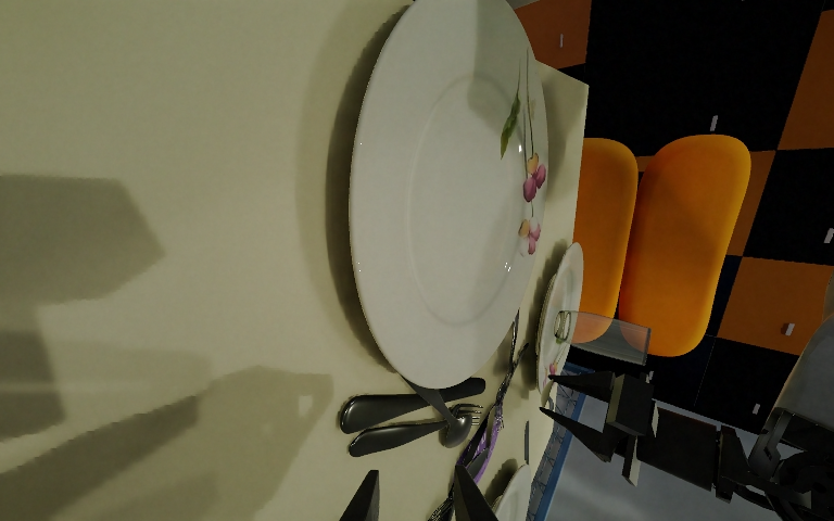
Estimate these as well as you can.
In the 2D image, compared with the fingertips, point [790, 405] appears higher.
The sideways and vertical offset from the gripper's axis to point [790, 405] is 0.313 meters right and 0.076 meters down.
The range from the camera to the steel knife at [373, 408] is 0.182 meters.
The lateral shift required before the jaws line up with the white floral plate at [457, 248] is 0.031 meters right.
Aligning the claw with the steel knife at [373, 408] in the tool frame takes 0.027 meters left and 0.033 meters down.
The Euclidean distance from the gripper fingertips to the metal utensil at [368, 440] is 0.100 meters.
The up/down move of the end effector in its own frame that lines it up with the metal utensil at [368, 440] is 0.056 meters down.
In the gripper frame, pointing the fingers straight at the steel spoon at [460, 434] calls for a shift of 0.040 meters right and 0.114 meters down.
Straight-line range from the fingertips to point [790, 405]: 0.350 meters.
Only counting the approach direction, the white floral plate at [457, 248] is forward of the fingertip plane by 0.137 meters.
